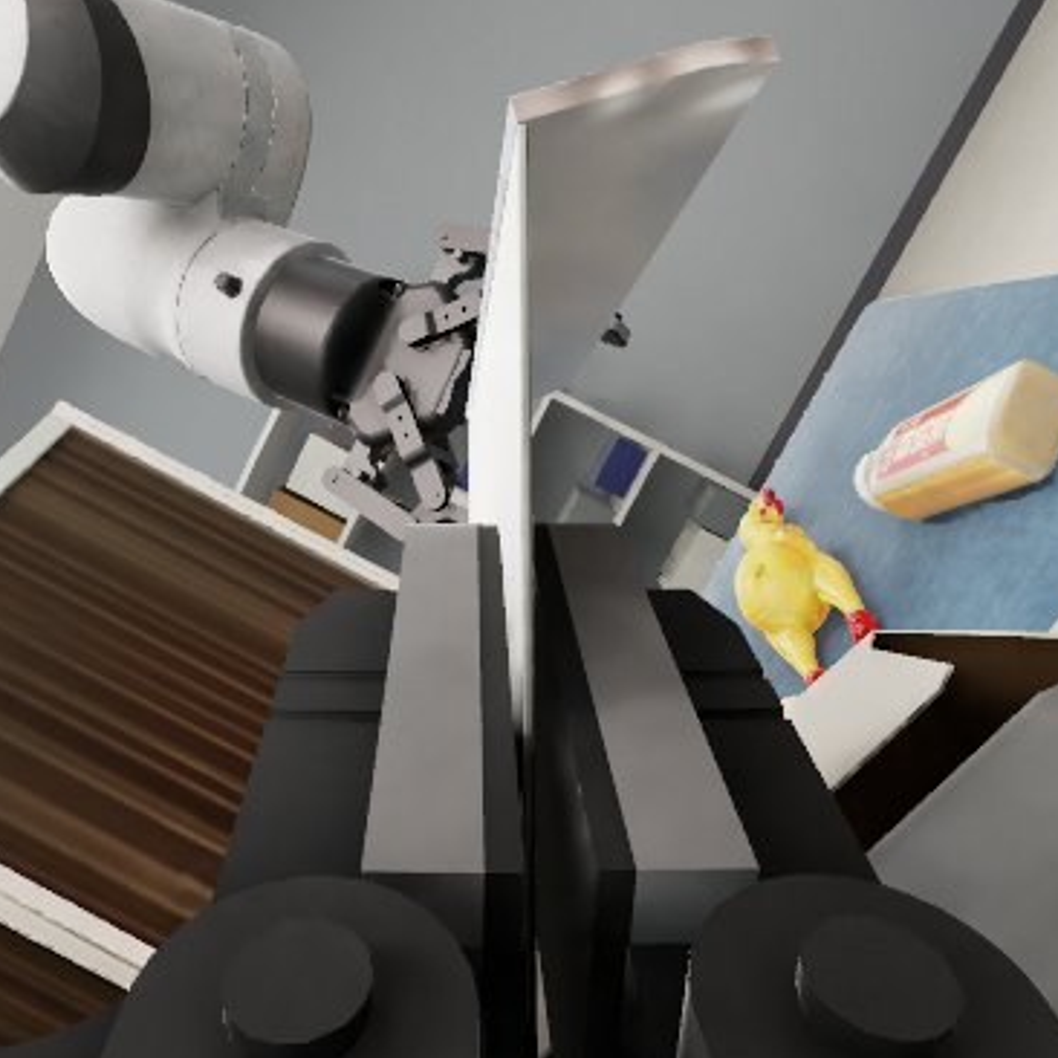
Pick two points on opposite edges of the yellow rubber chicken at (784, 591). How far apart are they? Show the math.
Physical span ≈ 7.0 cm
Opposite edges: (751, 621), (825, 555)
Apparent span = √((825 − 751)² + (621 − 555)²) = 99 px
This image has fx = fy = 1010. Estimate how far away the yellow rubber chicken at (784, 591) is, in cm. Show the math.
Depth = focal length × physical span ÷ apparent span = 1010 × 7.0 ÷ 99 = 71.4 cm
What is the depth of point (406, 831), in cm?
4.3
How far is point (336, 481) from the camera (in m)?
0.464
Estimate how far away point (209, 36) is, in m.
0.482
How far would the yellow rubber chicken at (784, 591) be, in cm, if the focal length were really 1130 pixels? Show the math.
Depth = focal length × physical span ÷ apparent span = 1130 × 7.0 ÷ 99 = 79.9 cm
